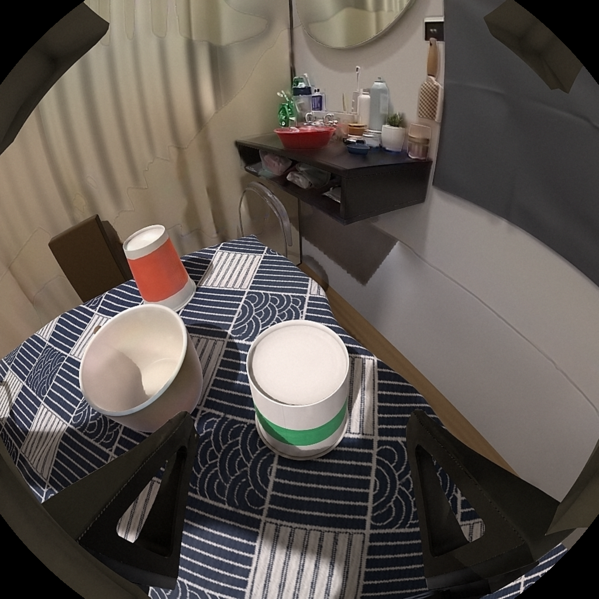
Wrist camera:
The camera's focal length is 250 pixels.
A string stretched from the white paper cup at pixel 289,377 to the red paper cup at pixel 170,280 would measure 21cm.
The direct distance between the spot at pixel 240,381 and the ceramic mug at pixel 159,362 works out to 9cm.
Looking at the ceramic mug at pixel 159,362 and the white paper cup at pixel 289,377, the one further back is the ceramic mug.
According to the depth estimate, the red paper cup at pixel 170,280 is 26cm from the camera.
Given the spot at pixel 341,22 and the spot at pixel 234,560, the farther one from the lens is the spot at pixel 341,22.
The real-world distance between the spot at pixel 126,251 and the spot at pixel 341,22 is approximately 94cm.
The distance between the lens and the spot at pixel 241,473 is 16cm.
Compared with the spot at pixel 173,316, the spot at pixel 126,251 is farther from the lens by 4cm.
